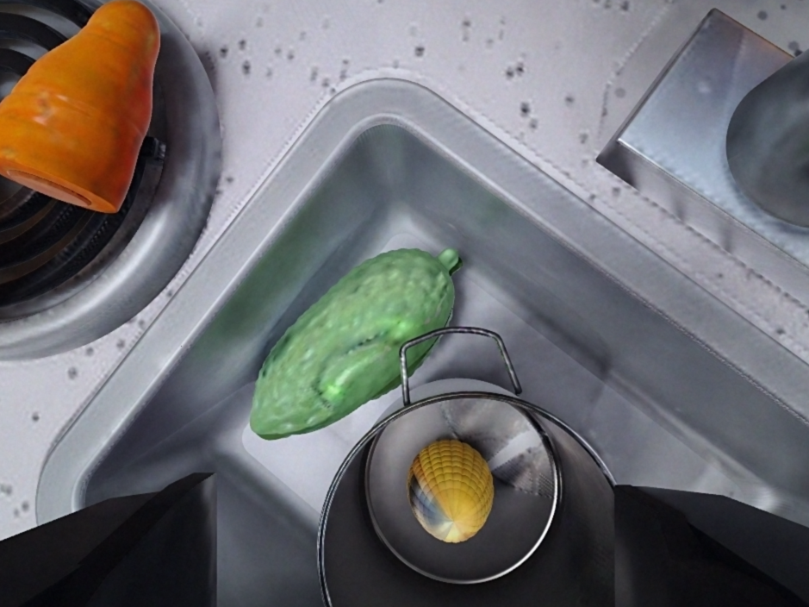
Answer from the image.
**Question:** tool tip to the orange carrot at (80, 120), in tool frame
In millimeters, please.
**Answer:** 79 millimetres left / 75 millimetres up / 49 millimetres forward

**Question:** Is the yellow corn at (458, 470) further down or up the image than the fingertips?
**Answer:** up

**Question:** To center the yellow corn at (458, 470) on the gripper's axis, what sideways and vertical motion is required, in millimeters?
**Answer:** 19 millimetres right / 35 millimetres down

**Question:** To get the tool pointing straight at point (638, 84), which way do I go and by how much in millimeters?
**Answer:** 76 millimetres right / 102 millimetres up

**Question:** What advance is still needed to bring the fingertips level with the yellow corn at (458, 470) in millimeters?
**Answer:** roughly 114 millimetres

